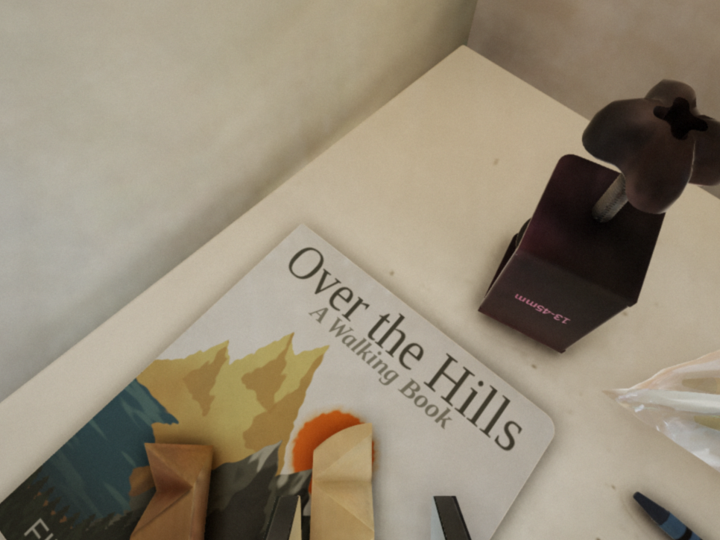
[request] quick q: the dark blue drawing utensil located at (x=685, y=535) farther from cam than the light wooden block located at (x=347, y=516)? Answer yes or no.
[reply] Yes
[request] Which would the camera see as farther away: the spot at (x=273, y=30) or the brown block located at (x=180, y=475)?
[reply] The spot at (x=273, y=30)
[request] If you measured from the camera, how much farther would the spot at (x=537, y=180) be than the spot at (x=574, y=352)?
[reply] Roughly 1.9 inches
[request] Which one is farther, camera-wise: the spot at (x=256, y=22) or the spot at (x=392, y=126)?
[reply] The spot at (x=392, y=126)
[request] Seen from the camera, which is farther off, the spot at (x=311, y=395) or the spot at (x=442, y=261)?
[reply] The spot at (x=442, y=261)
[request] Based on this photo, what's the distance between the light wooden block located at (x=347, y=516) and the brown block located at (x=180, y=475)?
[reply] Roughly 2.5 inches
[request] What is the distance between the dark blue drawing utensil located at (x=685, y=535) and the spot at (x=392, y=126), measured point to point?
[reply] Roughly 10.1 inches
